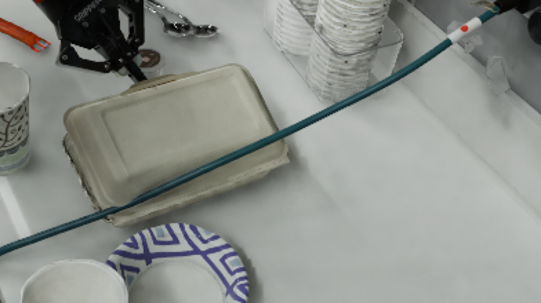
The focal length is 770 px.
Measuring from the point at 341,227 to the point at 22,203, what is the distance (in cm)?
36.4

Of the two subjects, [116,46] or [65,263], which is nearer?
[65,263]

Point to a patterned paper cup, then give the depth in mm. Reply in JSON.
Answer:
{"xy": [69, 292], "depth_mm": 705}

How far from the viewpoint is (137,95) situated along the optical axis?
2.777 ft

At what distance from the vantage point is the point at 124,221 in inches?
31.56

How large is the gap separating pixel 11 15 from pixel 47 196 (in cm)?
35.5

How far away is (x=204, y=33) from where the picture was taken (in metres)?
1.109

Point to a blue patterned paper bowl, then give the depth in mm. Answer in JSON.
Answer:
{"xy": [192, 267], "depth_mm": 825}

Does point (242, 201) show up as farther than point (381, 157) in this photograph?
No

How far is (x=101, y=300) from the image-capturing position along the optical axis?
711mm

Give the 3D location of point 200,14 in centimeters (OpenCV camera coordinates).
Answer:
(-10.5, -20.7, 114.8)

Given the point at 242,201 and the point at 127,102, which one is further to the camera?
the point at 242,201

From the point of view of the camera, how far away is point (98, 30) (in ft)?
2.828

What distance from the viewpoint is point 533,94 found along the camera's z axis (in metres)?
0.894

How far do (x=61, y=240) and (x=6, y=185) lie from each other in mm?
106

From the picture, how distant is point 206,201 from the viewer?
0.894 metres

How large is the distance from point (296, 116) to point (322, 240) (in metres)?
0.204

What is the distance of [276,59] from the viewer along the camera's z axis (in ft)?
3.577

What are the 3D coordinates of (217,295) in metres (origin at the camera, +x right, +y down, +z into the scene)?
(-0.056, 0.150, 0.804)
